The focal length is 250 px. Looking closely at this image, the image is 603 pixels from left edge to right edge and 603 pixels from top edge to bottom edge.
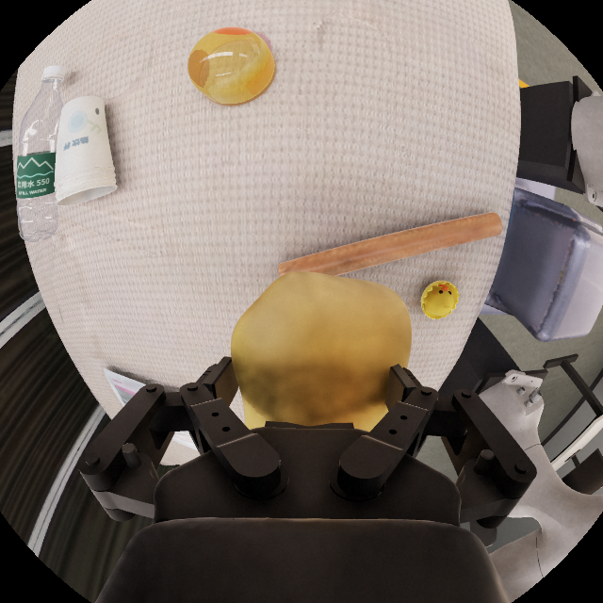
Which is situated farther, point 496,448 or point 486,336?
point 486,336

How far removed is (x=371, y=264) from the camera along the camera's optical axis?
22.6 cm

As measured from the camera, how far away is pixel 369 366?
0.117m

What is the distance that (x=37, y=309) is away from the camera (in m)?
0.418

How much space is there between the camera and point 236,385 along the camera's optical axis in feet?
0.455

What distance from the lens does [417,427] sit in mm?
66

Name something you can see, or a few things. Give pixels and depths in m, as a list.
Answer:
- translucent yellow dome toy [246, 54]: 0.116 m
- white paper cup [79, 125]: 0.129 m
- brown wooden stick [358, 251]: 0.221 m
- small yellow toy bird [440, 306]: 0.237 m

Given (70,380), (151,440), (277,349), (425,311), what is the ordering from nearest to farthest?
(151,440) < (277,349) < (425,311) < (70,380)

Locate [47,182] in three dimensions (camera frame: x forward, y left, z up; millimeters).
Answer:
(165, 298, 140)

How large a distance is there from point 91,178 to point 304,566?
0.905 ft

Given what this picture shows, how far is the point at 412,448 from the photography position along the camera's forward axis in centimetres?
7.5

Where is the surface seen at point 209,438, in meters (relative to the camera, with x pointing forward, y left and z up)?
(0.062, 0.026, -0.039)

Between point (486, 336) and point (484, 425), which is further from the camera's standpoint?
point (486, 336)

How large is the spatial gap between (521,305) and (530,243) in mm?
108

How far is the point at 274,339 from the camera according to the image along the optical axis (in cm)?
11.0

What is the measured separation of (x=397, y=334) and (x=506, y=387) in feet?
1.255

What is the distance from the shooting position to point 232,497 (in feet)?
0.155

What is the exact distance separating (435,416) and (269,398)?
7.4 cm
